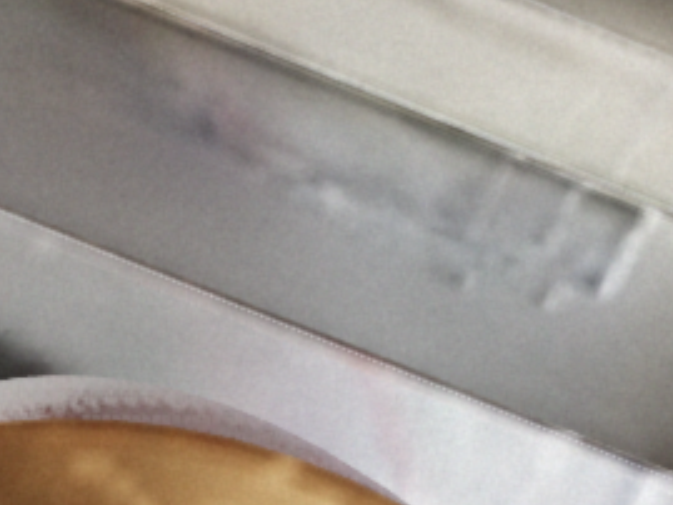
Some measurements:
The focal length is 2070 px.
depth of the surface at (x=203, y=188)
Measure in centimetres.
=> approximately 31 centimetres
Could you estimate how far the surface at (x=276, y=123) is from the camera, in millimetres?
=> approximately 315 millimetres
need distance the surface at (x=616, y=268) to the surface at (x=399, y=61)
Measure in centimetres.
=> approximately 5 centimetres
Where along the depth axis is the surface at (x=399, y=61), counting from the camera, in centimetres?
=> approximately 31 centimetres
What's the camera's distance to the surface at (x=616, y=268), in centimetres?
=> approximately 32 centimetres
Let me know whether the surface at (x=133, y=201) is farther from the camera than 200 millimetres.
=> yes
